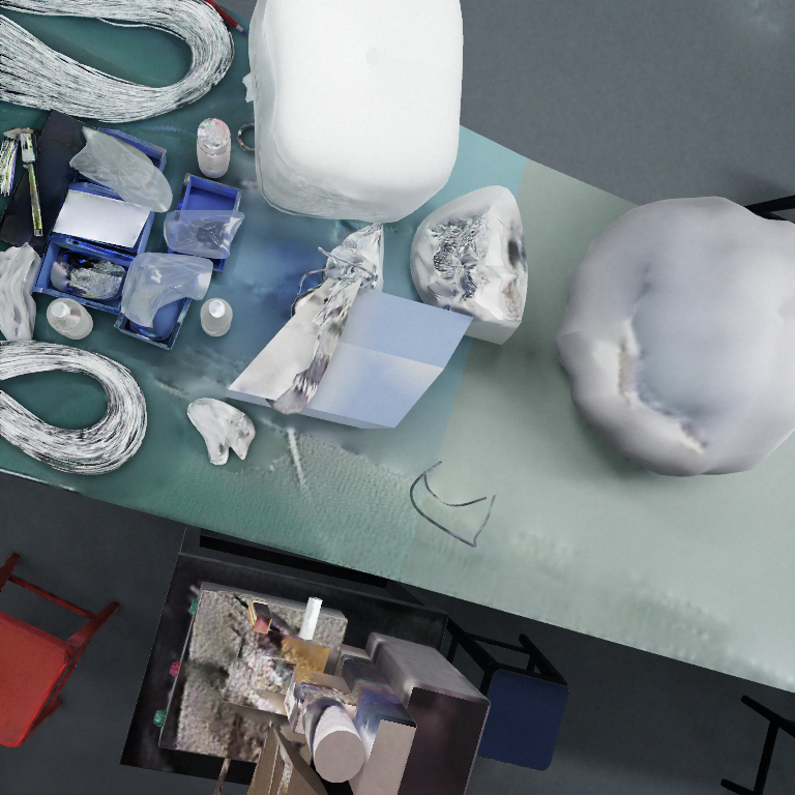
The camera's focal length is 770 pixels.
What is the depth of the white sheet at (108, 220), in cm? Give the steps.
Real size: about 17.3 cm
Edge pixels: (61, 210), (141, 228)
Size in pixels = sqrt((141 - 61)^2 + (228 - 210)^2) = 82 px
Depth = focal length * real size / size in pixels = 770 * 17.3 / 82 = 162.5 cm
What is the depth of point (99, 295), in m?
1.673
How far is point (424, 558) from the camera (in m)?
1.861
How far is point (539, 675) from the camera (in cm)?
225.2
